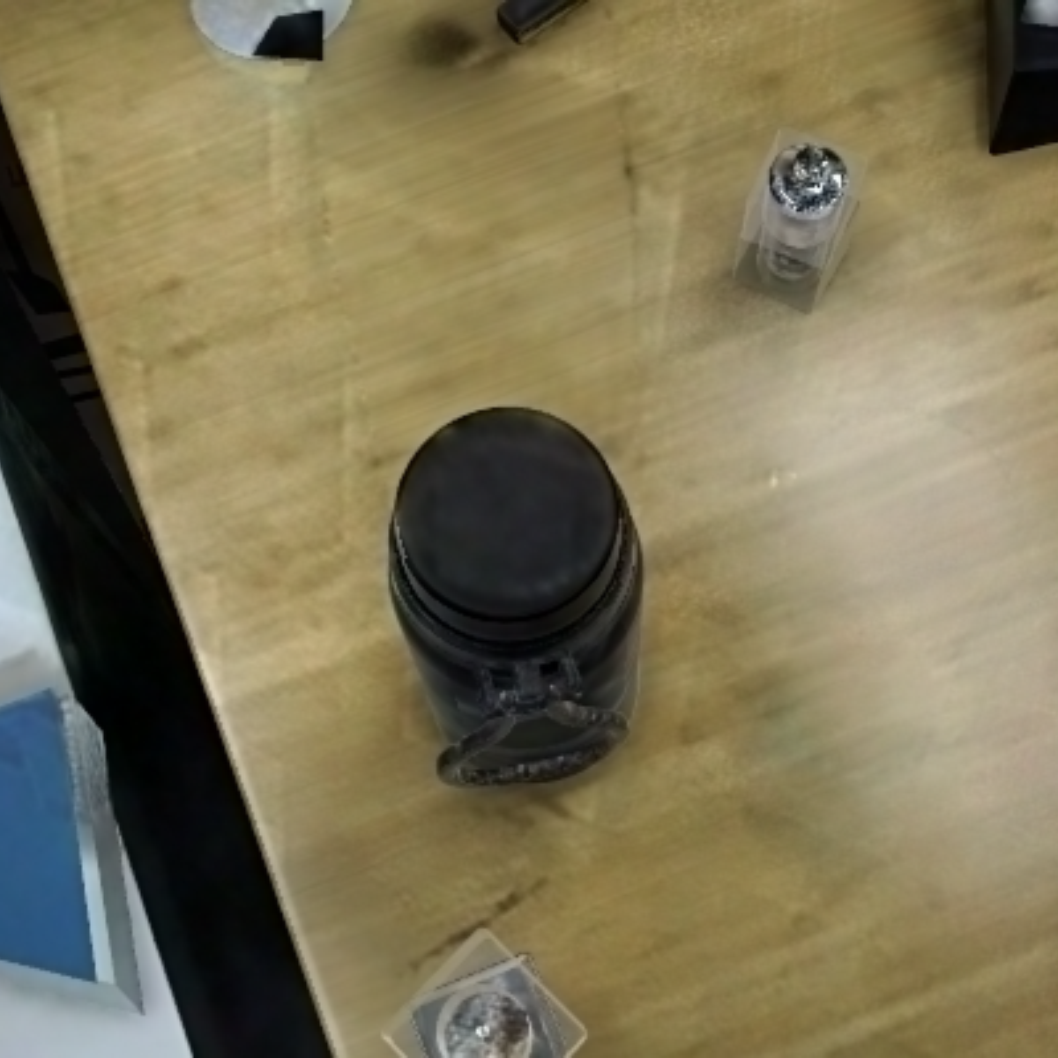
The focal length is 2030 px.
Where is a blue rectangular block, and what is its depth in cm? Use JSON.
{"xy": [59, 919], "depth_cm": 80.5}
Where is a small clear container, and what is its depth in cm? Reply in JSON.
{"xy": [781, 263], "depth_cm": 82.2}
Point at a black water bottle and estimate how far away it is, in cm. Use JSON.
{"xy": [535, 733], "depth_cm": 70.8}
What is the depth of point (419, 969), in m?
0.79
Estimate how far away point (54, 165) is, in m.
0.90
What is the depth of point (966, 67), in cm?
88.4
